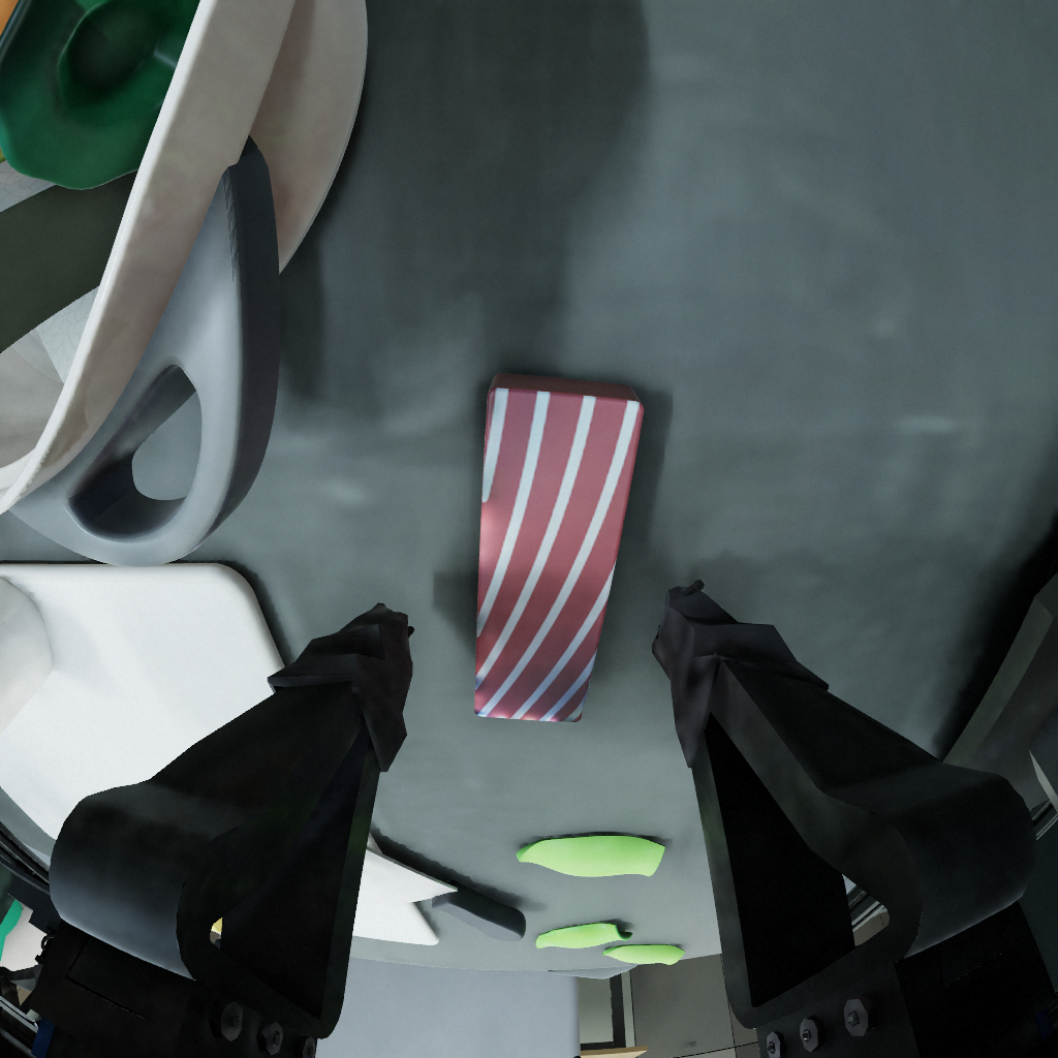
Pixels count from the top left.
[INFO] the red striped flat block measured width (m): 0.025
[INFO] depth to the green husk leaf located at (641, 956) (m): 0.251
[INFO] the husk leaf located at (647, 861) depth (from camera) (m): 0.168
